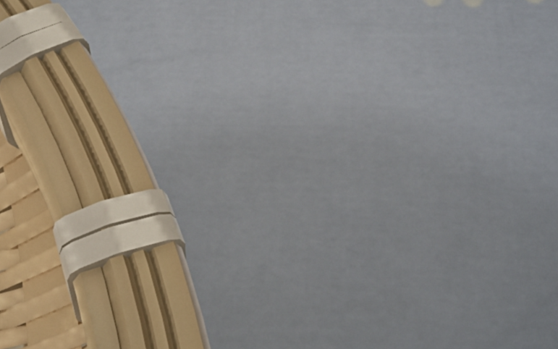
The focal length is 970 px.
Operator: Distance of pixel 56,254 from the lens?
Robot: 13.6 cm.
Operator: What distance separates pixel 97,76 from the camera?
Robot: Roughly 11.3 cm from the viewpoint.
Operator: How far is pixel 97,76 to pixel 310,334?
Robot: I'd say 21.7 cm.
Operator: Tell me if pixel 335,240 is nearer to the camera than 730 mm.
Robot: yep
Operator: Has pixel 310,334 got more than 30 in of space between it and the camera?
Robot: nope
